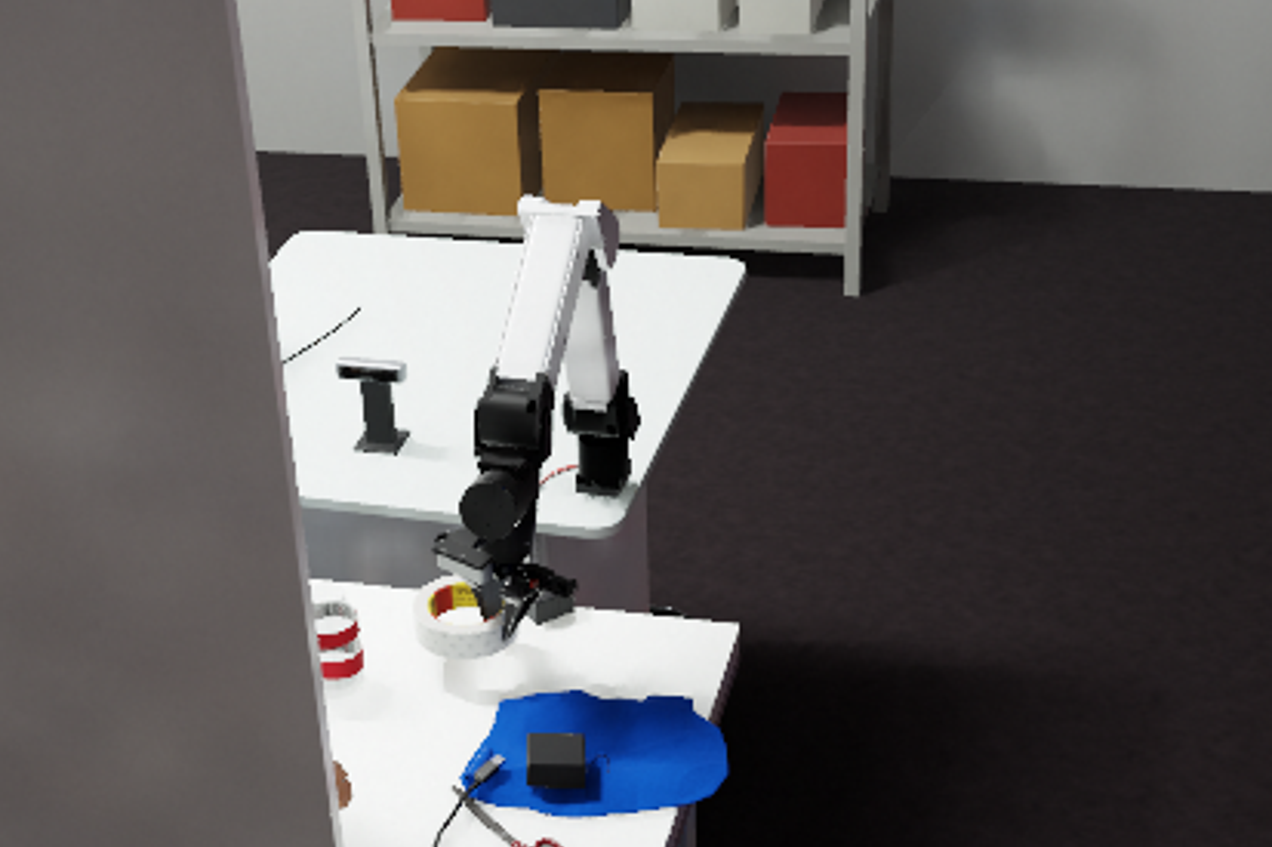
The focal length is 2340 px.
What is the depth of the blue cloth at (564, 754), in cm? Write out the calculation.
Actual span ≈ 25.8 cm
Edge pixels: (471, 754), (726, 754)
Apparent span = 726 - 471 = 255 px
Distance = focal length × actual span / apparent span = 2340 × 25.8 / 255 = 236.8 cm
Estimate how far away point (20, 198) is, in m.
1.807
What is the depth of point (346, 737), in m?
2.467
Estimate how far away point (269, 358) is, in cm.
181.2
